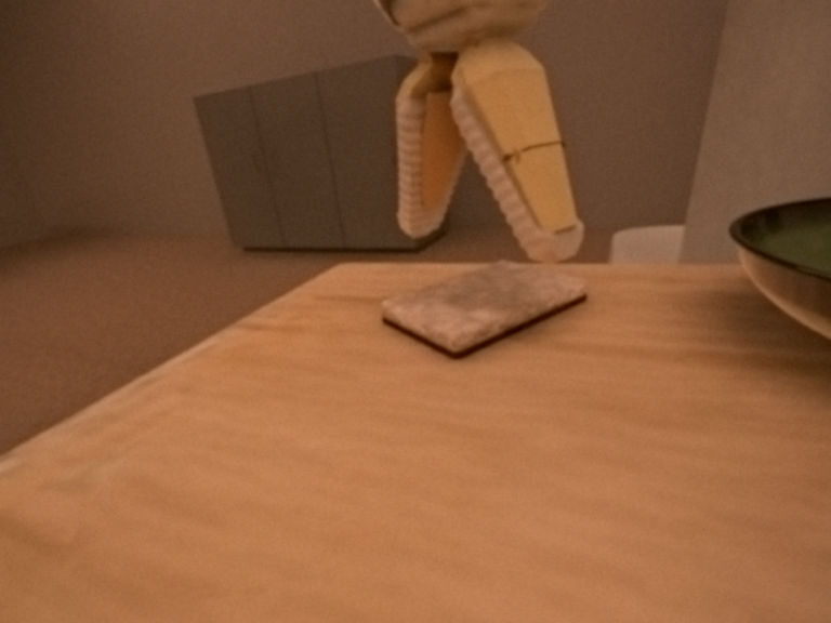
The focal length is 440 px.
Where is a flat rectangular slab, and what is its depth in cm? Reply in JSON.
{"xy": [482, 310], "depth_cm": 22.9}
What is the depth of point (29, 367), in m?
1.369
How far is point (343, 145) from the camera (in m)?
2.013
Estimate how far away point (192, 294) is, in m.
1.912
